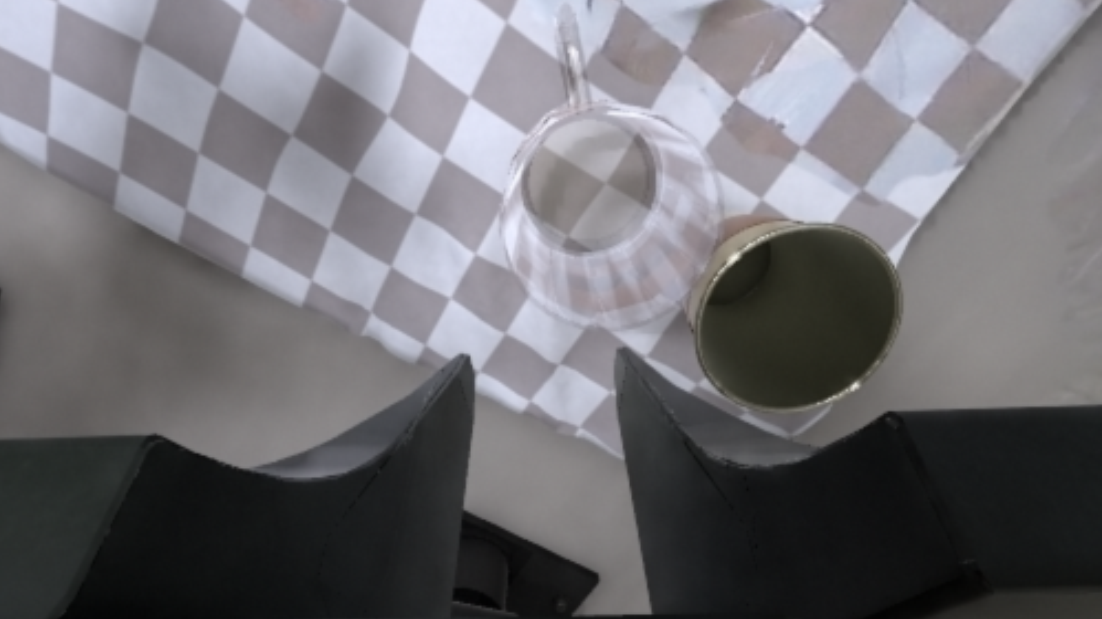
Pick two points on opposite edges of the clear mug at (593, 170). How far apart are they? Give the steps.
Actual span ≈ 7.3 cm
Endpoints: (517, 149), (724, 208)
Apparent span = sqrt((724 - 517)^2 + (208 - 149)^2) = 215 px
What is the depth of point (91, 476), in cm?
3.5
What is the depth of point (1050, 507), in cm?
3.0
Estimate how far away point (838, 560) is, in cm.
4.1
